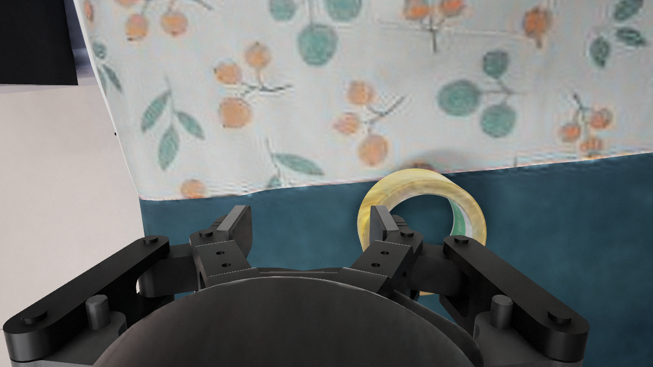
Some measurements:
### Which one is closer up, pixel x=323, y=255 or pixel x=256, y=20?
Pixel x=256, y=20.

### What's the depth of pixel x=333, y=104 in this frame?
12.7 inches.

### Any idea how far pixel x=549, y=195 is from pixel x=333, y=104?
8.4 inches.

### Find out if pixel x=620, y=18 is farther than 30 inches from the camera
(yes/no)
No.

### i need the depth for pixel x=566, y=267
14.3 inches.

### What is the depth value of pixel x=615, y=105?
12.9 inches.

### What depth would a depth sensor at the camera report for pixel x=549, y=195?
13.6 inches.

